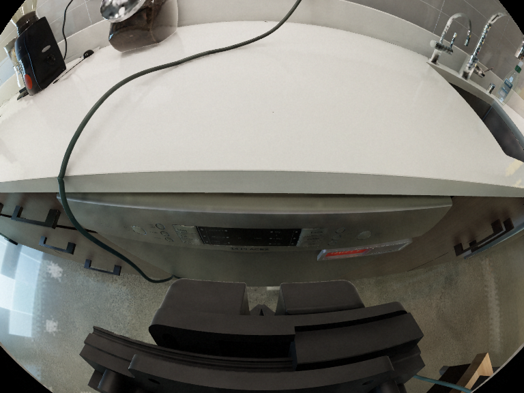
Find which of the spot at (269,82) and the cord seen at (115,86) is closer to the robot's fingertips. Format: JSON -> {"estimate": "spot at (269,82)"}
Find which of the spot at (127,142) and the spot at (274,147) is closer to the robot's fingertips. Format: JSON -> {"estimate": "spot at (274,147)"}
